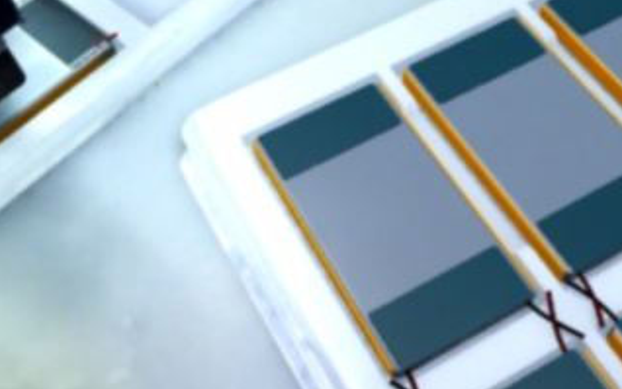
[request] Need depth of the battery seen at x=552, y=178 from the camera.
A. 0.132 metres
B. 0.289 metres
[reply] B. 0.289 metres
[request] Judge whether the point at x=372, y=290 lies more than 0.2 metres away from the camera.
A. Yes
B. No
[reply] A. Yes
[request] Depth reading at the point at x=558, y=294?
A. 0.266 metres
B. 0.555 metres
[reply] A. 0.266 metres
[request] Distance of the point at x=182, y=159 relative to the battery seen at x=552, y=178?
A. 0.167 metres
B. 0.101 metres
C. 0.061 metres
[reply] A. 0.167 metres
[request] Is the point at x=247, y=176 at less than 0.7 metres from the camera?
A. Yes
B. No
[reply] A. Yes
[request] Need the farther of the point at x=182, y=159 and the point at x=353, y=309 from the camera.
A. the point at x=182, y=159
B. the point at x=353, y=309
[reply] A. the point at x=182, y=159
